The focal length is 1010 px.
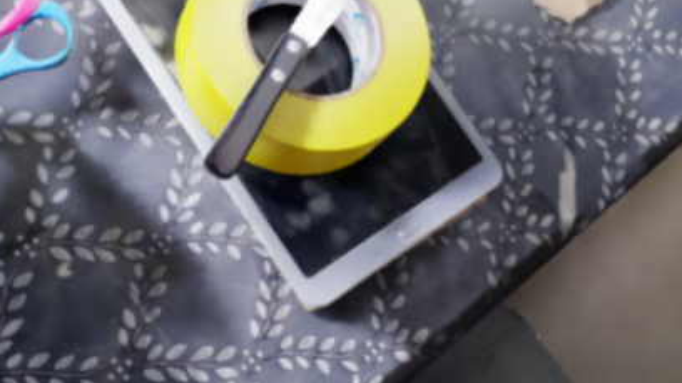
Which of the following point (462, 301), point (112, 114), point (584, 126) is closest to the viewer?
point (112, 114)

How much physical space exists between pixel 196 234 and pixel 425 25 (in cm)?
17.8

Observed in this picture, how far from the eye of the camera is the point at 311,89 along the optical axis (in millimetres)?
585

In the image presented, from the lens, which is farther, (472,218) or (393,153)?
(472,218)

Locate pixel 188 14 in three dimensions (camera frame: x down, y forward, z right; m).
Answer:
(-0.093, 0.529, -0.081)

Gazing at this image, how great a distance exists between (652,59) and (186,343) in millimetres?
401

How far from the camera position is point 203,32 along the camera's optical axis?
52.4 cm

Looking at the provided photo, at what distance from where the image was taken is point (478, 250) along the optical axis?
647 millimetres

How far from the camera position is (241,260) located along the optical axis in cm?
59.2

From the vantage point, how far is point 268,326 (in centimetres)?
58.5

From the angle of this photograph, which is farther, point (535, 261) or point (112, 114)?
point (535, 261)

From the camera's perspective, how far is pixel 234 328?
57.8 centimetres

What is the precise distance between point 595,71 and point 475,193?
0.18 meters

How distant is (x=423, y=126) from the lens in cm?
60.2

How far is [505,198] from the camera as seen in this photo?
2.180 ft

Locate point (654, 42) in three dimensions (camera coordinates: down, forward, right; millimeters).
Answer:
(-109, 741, 231)

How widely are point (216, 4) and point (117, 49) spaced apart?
100mm
